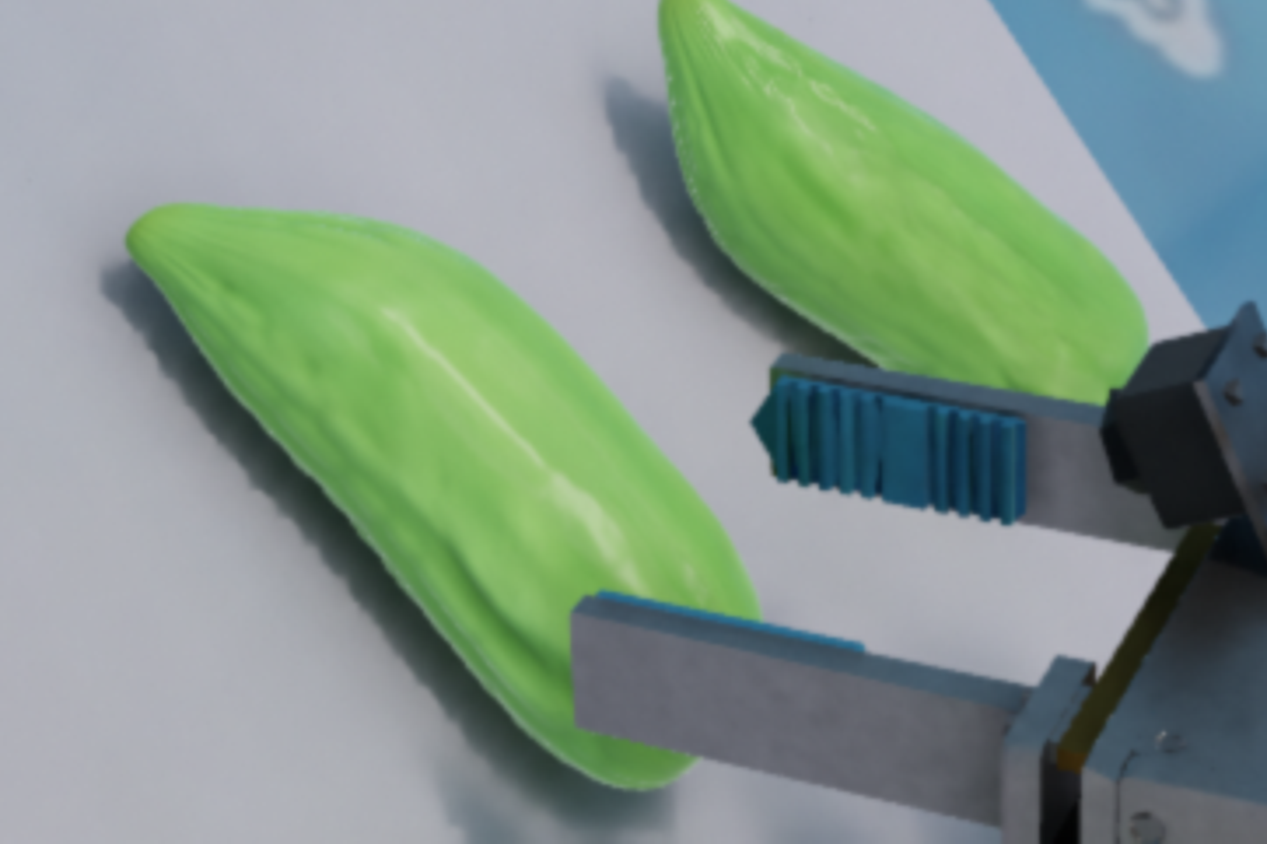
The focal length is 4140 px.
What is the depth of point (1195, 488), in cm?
64.6
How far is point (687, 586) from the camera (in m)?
0.702
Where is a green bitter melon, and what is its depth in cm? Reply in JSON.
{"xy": [425, 457], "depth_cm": 69.7}
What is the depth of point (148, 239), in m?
0.706
